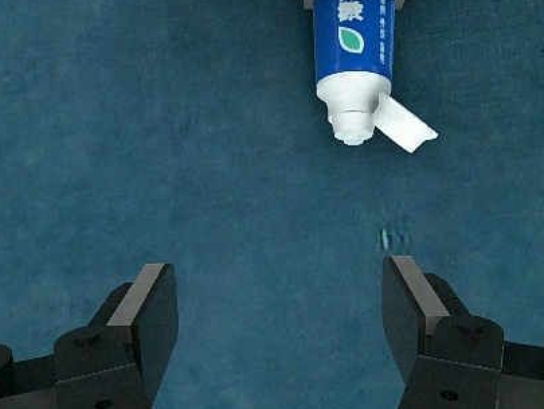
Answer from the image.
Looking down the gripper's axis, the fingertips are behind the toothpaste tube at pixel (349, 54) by 13.1 cm.
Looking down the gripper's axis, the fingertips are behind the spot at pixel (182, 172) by 15.2 cm.
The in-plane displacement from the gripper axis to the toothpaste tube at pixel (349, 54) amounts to 3.3 cm right and 6.1 cm up.
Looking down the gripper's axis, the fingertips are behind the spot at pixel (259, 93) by 16.7 cm.
